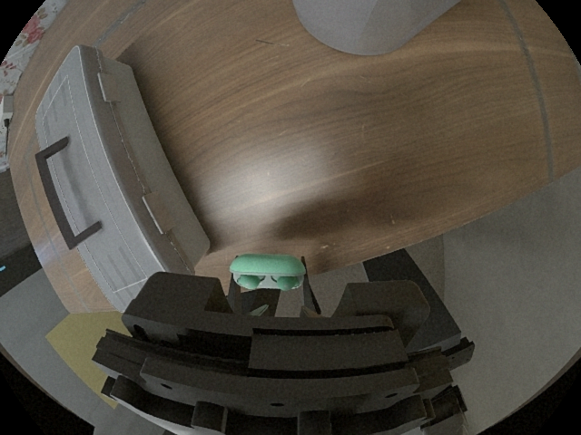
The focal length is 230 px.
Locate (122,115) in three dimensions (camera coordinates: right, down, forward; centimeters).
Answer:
(-18.1, -11.0, 17.8)

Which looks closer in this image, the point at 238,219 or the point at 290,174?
the point at 290,174

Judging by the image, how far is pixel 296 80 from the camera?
204 millimetres

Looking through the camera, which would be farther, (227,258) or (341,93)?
(227,258)

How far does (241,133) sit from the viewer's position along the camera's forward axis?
0.228 m

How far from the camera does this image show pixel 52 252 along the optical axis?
356 mm

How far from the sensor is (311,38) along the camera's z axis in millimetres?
186

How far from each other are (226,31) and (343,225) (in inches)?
10.46

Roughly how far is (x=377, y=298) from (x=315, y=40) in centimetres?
25.0

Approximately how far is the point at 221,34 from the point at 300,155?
0.174m

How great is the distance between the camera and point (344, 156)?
22.5 cm

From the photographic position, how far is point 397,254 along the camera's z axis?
62.1cm

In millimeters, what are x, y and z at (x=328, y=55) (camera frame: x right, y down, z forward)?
(39, -169, 192)

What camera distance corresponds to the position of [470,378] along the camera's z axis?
82.8 centimetres

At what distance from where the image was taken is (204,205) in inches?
10.22

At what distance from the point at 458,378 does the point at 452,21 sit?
1.927 metres
